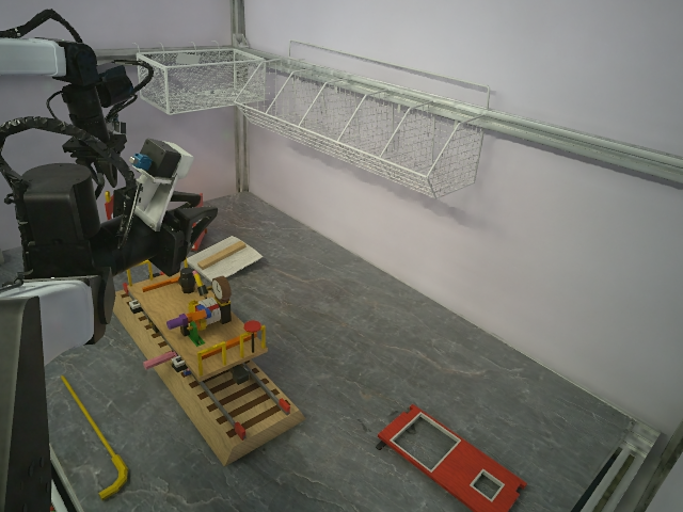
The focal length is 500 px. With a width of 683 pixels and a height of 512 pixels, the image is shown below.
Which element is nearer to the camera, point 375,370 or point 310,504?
point 310,504

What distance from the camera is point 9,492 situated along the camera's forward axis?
203mm

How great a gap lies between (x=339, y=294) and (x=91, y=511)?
57.3 cm

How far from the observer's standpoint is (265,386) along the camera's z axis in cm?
74.1

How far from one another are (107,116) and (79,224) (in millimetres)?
604

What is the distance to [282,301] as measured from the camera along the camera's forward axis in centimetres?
99.3

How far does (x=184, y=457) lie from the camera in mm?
667

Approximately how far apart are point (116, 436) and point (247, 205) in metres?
0.794

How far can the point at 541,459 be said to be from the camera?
712 mm

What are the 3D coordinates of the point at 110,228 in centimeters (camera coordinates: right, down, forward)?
(-24.2, -2.9, 51.9)

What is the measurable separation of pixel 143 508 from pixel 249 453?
142mm

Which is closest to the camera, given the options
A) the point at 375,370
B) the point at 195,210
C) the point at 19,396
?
the point at 19,396

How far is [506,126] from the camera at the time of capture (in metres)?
0.817

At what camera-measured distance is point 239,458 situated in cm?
67.2

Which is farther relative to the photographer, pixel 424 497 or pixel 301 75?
pixel 301 75

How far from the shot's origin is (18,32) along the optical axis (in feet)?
2.577

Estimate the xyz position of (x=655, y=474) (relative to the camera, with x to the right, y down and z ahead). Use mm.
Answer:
(489, 340, 771)
